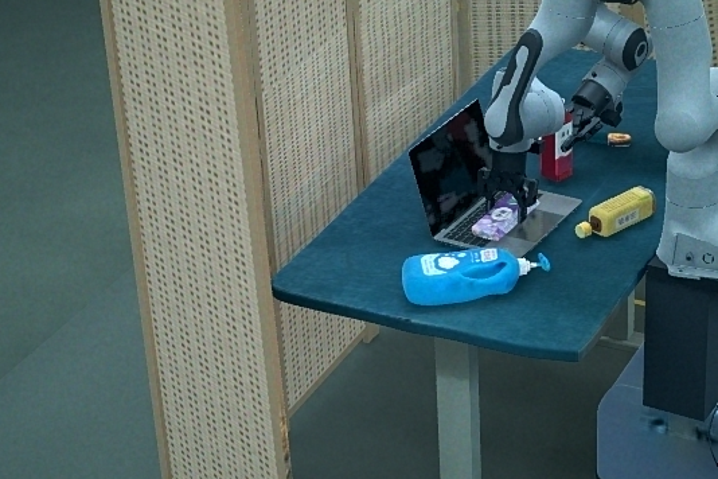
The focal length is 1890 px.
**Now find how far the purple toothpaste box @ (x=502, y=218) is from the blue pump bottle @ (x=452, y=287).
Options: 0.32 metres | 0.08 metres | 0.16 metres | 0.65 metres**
0.32 metres

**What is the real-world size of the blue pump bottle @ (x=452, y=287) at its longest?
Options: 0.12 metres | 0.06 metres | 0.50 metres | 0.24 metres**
0.24 metres

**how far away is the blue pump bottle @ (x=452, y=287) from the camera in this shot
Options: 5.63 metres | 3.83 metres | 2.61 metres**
3.83 metres

